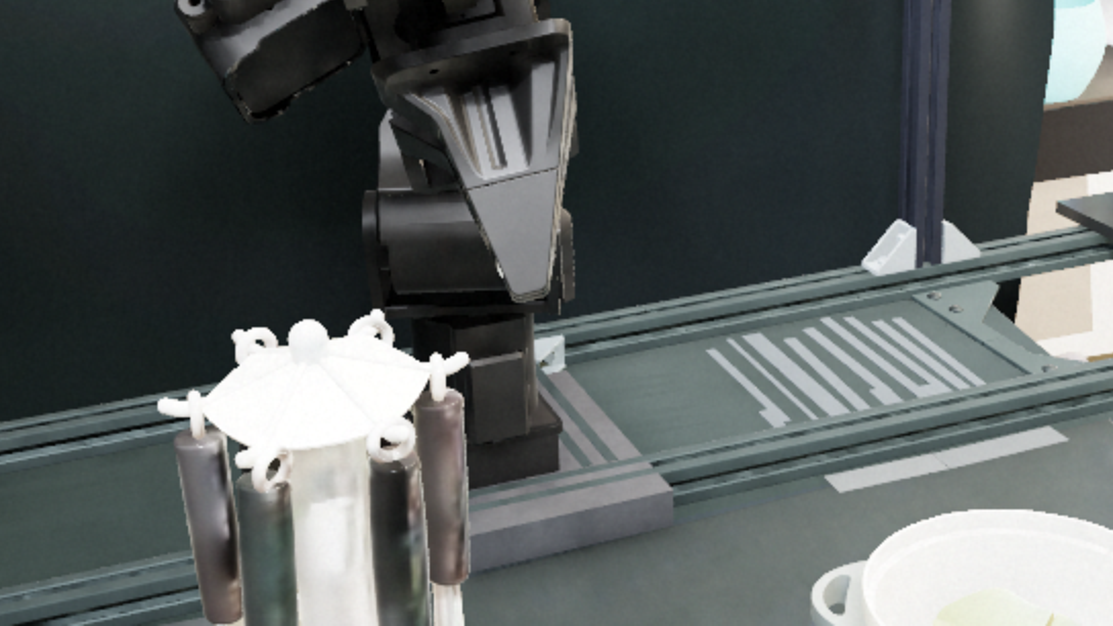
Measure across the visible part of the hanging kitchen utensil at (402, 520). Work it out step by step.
True size ≈ 1.4 cm
Edges: (370, 523), (425, 519)
Size in the image = √((425 − 370)² + (523 − 519)²) = 55 px
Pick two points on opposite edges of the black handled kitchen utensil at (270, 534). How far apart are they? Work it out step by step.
True size ≈ 1.4 cm
Edges: (239, 536), (294, 534)
Size in the image = √((294 − 239)² + (536 − 534)²) = 55 px
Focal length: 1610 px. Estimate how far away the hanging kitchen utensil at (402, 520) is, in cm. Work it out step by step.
Distance from the camera = focal length × true size / size in the image = 1610 × 1.4 / 55 = 41.0 cm
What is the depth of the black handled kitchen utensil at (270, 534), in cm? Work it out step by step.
Distance from the camera = focal length × true size / size in the image = 1610 × 1.4 / 55 = 41.0 cm
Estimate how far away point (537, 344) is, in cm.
88.6
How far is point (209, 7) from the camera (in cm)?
47.3
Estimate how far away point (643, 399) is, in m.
0.863
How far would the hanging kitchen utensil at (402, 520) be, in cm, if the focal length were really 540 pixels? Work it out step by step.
Distance from the camera = focal length × true size / size in the image = 540 × 1.4 / 55 = 13.7 cm
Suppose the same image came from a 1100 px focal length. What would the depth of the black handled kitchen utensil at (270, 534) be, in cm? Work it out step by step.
Distance from the camera = focal length × true size / size in the image = 1100 × 1.4 / 55 = 28.0 cm
